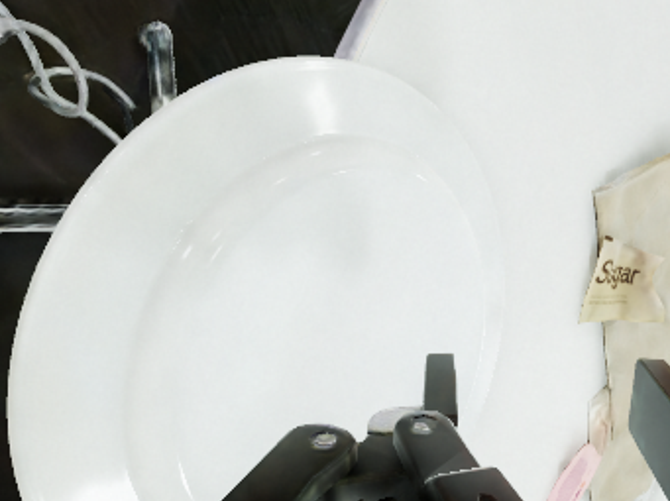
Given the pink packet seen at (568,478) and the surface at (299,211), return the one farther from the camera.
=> the pink packet seen at (568,478)
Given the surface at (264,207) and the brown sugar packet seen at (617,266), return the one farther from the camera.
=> the brown sugar packet seen at (617,266)
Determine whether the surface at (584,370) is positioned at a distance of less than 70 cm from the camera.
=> yes
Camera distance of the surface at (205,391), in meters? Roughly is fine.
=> 0.17 m
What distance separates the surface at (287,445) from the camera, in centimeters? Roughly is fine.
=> 11 cm
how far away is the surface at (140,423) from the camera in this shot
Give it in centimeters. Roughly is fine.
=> 16 cm
